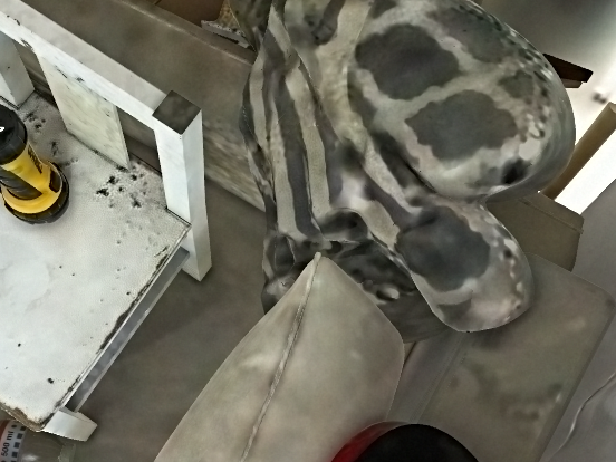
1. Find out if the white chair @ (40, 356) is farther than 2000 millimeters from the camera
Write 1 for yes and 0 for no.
0
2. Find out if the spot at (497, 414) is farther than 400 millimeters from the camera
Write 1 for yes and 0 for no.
1
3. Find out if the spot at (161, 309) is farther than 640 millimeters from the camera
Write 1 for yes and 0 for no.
1
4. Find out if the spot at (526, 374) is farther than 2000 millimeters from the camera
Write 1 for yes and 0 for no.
0
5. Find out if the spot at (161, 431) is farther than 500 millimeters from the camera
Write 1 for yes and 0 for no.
1
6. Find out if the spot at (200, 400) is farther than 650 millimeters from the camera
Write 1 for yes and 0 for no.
1
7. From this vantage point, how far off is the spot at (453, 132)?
It's about 846 millimeters away.
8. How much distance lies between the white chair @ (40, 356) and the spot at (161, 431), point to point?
Straight line: 314 millimeters.
